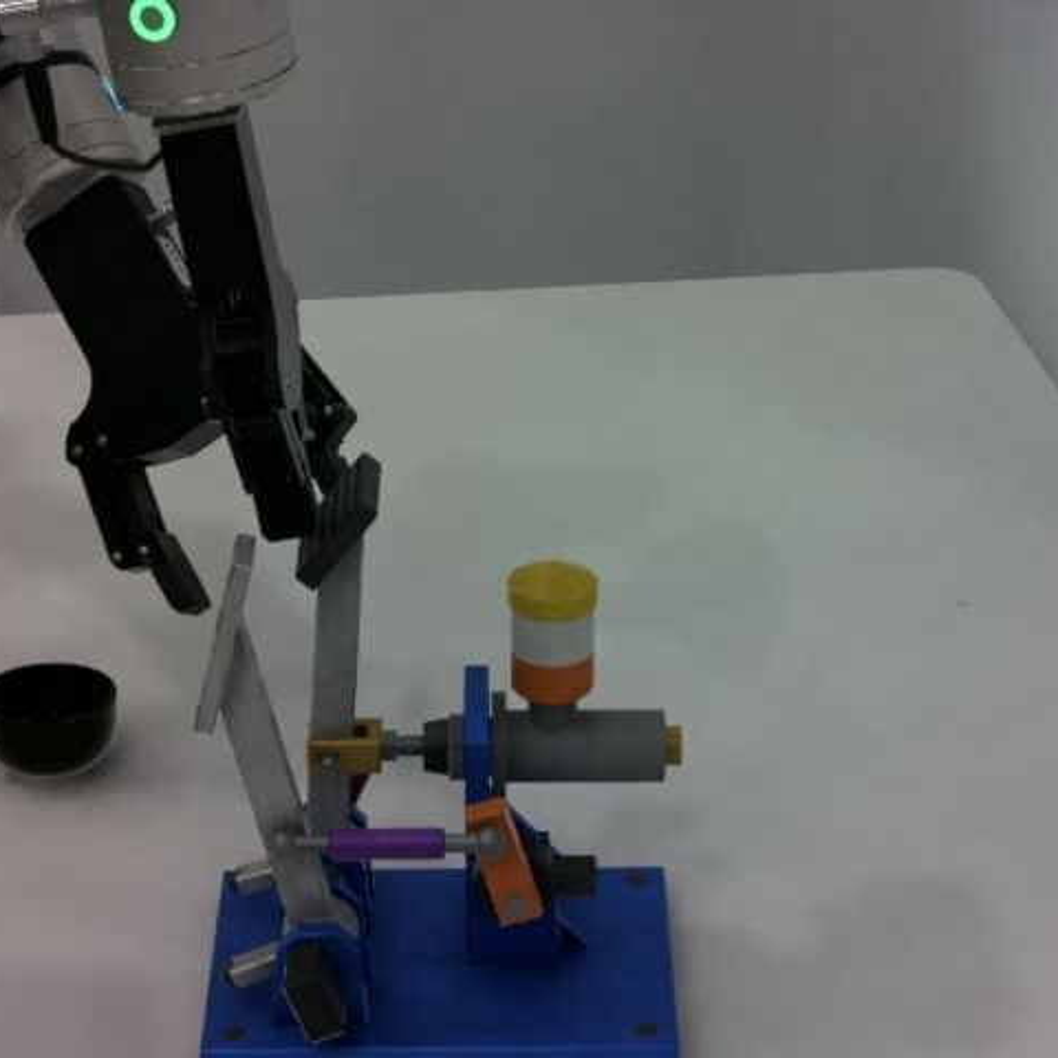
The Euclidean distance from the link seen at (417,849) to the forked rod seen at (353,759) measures 63mm.
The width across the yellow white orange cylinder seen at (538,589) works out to 27mm.
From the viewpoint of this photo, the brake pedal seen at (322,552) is 1173mm away.
